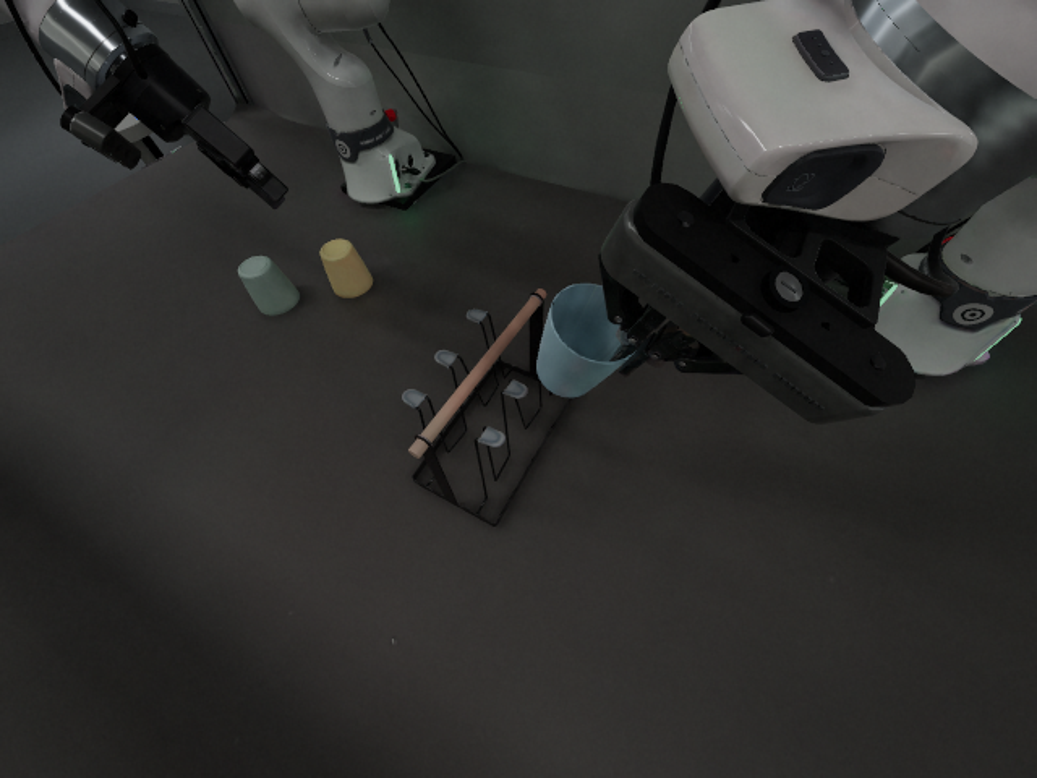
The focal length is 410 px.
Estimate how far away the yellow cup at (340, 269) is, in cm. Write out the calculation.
Real size ≈ 6.9 cm
Opposite edges: (327, 277), (362, 259)
Size in the image = √((362 − 327)² + (277 − 259)²) = 39 px
Depth = focal length × real size / size in the image = 410 × 6.9 / 39 = 72.5 cm
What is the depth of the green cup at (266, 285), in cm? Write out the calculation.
Real size ≈ 6.8 cm
Opposite edges: (251, 297), (283, 273)
Size in the image = √((283 − 251)² + (297 − 273)²) = 40 px
Depth = focal length × real size / size in the image = 410 × 6.8 / 40 = 69.7 cm
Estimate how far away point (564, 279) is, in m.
0.772
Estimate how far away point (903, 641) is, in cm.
44.2
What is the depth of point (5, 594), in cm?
50.9
